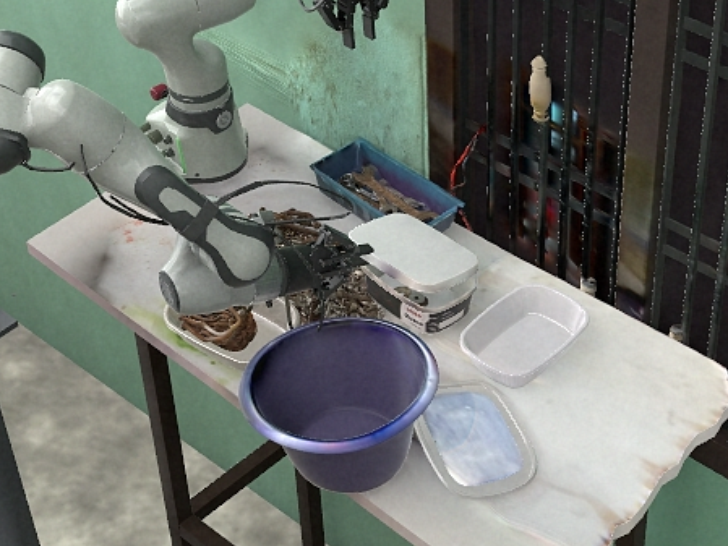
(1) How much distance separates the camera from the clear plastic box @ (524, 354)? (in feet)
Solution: It's roughly 8.9 ft from the lens.
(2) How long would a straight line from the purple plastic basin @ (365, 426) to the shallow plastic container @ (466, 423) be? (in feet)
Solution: About 0.5 ft.
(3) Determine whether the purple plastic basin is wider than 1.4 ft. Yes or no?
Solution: no
